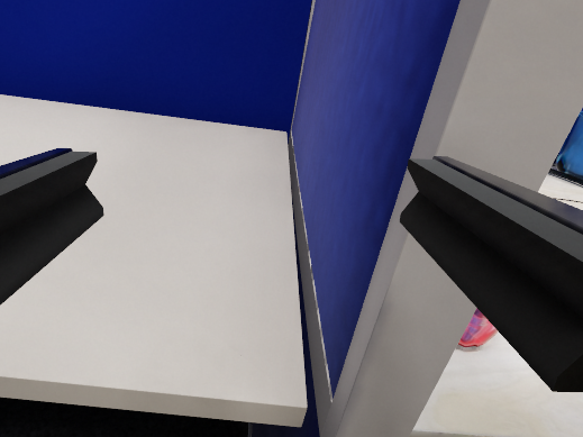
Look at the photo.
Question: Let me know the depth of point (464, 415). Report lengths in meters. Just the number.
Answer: 0.296

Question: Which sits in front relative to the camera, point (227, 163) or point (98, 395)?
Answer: point (98, 395)

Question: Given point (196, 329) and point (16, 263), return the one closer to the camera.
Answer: point (16, 263)

